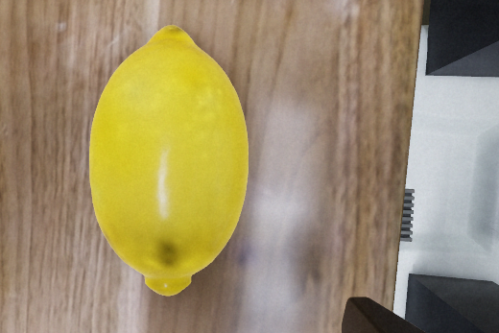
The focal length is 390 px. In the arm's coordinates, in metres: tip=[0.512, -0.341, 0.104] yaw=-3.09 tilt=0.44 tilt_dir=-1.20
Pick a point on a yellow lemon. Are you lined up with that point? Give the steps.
Yellow lemon: pixel (152, 195)
Spot straight below the gripper: (180, 256)
Gap right in the picture ≈ -0.007 m
Gap up in the picture ≈ 0.021 m
Picture right, in the arm's axes = (cos(yaw), sin(yaw)) = (cos(-3.09), sin(-3.09)) = (-0.999, -0.052)
Picture up, in the arm's axes = (-sin(yaw), cos(yaw)) = (0.052, -0.999)
Move = gap right · picture right + gap up · picture up = -0.007 · (-0.999, -0.052) + 0.021 · (0.052, -0.999) = (0.008, -0.021) m
Target = tip + move = (0.512, -0.341) + (0.008, -0.021) = (0.520, -0.362) m
Distance to move = √(0.008² + (-0.021)²) = 0.022 m
Lined up (within 0.02 m)? 0.022 ≥ 0.02, so no
